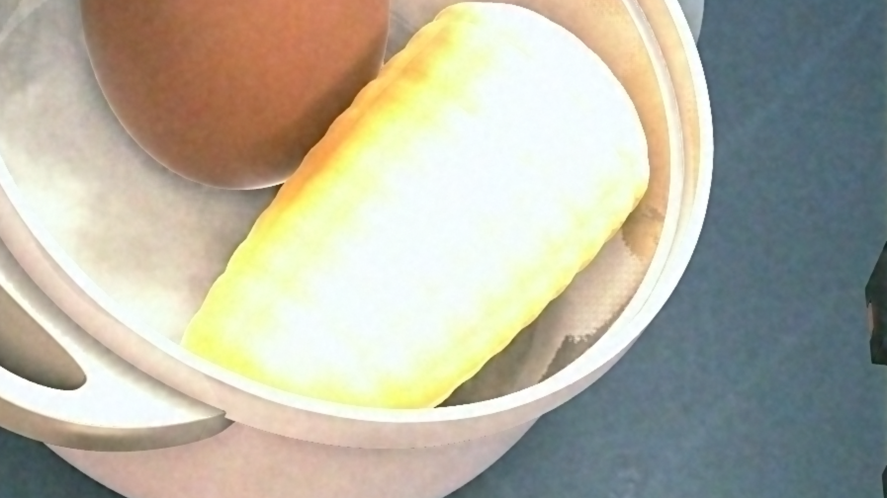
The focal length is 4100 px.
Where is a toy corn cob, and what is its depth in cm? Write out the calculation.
Location: (467, 242)
Edge pixels: (320, 140), (529, 324)
Span in the image = sqrt((529 - 320)^2 + (324 - 140)^2) = 278 px
True span ≈ 4.2 cm
Distance from the camera = focal length * true span / span in the image = 4100 * 4.2 / 278 = 61.9 cm
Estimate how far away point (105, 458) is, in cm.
60.5
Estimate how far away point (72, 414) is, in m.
0.568
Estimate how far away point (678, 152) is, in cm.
62.3
